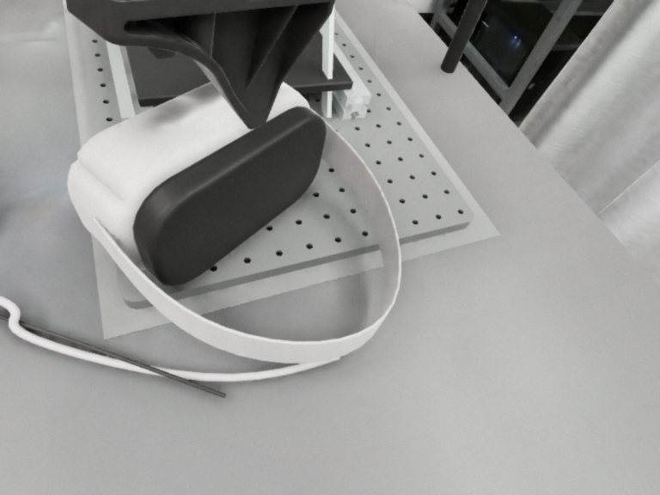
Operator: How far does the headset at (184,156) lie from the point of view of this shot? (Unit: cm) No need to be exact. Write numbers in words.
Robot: Twenty-four centimetres.
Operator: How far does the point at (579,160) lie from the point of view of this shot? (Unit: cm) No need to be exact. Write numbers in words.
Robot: One hundred seventy-seven centimetres.
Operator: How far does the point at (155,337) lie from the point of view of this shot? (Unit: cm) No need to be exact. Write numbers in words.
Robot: Twenty-eight centimetres.
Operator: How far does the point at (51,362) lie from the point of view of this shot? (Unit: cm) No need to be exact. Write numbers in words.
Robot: Twenty-six centimetres.
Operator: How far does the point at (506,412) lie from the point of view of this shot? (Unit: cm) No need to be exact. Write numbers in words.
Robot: Twenty-nine centimetres.
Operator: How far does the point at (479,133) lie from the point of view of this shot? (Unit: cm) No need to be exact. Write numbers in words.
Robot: Forty-eight centimetres.
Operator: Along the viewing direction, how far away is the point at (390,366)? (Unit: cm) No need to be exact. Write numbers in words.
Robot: Thirty centimetres.
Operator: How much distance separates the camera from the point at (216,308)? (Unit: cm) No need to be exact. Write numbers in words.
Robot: Thirty centimetres.
